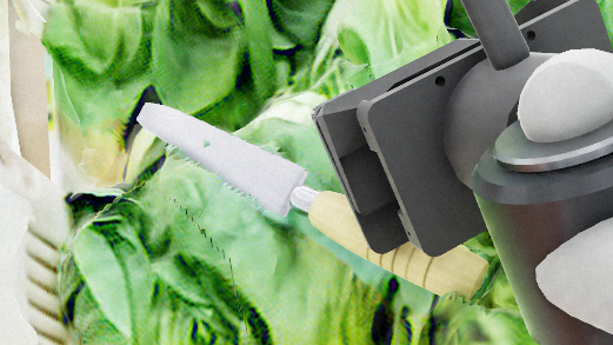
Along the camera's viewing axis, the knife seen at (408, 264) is 339 millimetres out.
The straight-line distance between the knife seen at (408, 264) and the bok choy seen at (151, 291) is 116 millimetres.
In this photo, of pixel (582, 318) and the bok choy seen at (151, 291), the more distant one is the bok choy seen at (151, 291).
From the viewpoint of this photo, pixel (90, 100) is 438 millimetres away.
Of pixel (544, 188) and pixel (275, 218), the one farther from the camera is pixel (275, 218).
